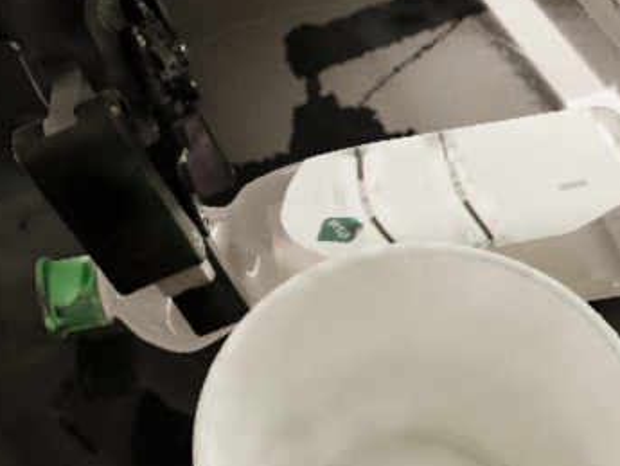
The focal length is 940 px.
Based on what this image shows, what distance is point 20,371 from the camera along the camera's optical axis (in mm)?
369

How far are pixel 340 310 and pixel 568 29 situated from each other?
0.808ft

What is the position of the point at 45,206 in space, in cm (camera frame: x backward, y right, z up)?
(-42.3, -11.9, 1.2)

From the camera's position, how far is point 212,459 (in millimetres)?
251

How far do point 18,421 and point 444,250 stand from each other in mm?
182

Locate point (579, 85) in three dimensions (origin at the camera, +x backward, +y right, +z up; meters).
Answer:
(-0.445, 0.127, 0.069)

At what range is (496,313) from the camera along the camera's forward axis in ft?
0.955

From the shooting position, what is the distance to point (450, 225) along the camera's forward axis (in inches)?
12.97

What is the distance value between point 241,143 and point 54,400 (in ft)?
0.485

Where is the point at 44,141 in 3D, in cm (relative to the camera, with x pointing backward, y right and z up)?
(-24.0, -6.8, 2.3)

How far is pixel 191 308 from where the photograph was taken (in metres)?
0.314

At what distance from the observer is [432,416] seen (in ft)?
1.072

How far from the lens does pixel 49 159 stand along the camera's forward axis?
242 millimetres

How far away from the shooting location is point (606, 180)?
33.6 cm

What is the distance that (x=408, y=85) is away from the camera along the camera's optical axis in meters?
0.454

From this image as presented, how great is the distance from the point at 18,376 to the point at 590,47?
306 millimetres

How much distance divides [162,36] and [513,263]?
0.141 m
